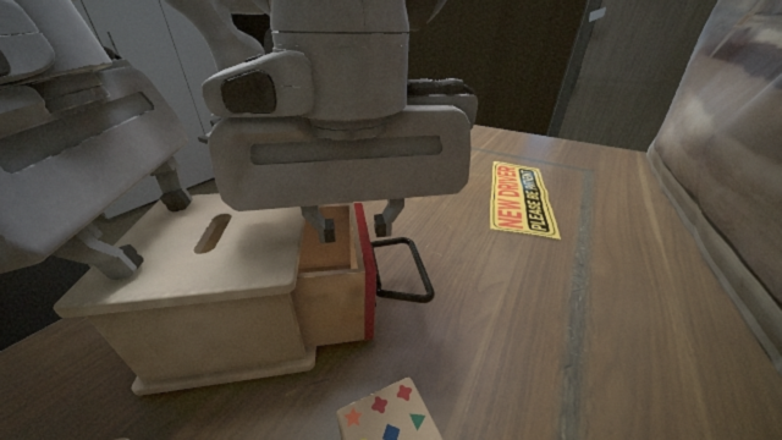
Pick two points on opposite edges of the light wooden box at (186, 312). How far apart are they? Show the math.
Real size ≈ 15.8 cm
Edge pixels: (171, 211), (197, 387)
Size in the image = √((197 - 171)² + (387 - 211)²) = 178 px
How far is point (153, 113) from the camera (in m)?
0.257
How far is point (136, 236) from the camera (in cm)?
25.0
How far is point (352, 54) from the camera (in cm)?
16.3
